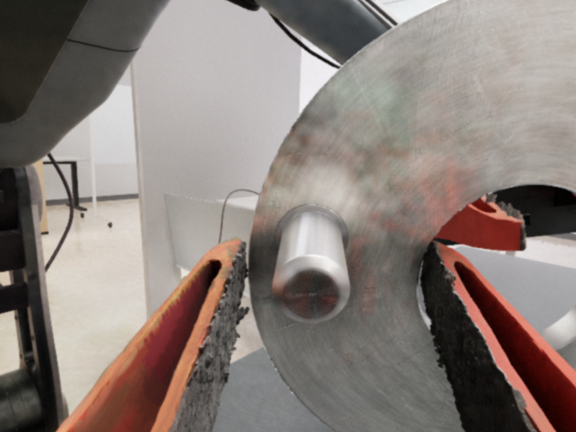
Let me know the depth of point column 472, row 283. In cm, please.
roughly 8.2 centimeters
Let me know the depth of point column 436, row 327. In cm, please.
roughly 8.3 centimeters
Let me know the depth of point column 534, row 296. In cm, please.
roughly 55.4 centimeters
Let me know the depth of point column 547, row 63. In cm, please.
roughly 7.5 centimeters
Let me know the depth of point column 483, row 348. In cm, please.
roughly 6.3 centimeters
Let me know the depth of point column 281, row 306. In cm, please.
roughly 7.1 centimeters
